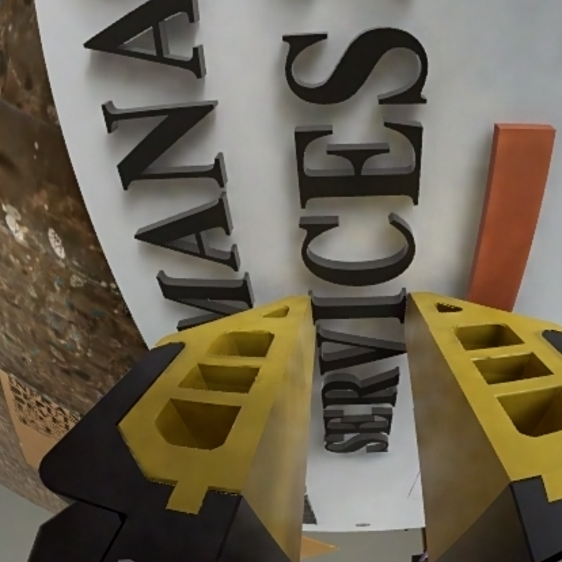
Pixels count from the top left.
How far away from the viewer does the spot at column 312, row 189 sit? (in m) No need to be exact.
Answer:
Roughly 0.07 meters from the viewpoint.
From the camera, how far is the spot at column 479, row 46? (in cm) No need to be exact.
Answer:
5 centimeters.
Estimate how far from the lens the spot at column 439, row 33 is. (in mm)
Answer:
Approximately 54 millimeters.
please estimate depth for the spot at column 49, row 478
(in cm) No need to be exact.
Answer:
The depth is 4 centimeters.
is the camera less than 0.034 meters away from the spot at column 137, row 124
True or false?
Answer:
False
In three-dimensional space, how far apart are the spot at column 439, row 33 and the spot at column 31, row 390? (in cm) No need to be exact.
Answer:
roughly 44 centimeters
